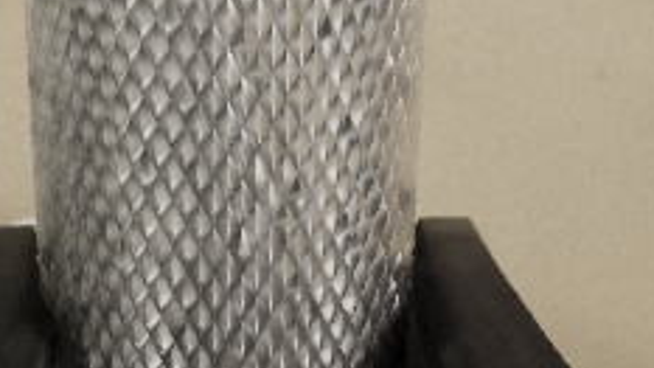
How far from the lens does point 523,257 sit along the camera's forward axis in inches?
13.23

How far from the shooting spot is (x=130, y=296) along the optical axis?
9.9 cm

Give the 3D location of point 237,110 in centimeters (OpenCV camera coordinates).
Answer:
(-0.5, -0.4, 9.3)

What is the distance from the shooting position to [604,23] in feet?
1.122

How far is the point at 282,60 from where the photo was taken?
0.301 feet

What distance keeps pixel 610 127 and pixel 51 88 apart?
251 mm

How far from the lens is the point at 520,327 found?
105mm

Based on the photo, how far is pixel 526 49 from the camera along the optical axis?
345 mm

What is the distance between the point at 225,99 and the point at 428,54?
0.260m

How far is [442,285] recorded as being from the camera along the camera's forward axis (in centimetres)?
11.0

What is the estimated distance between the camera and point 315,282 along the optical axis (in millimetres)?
99

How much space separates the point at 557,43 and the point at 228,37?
260 mm

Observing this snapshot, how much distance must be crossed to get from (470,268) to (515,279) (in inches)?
8.89

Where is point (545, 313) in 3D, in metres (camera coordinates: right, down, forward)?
(0.044, 0.026, 0.333)

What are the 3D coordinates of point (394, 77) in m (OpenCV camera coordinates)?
(0.004, -0.006, 0.098)

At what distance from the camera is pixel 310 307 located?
100mm
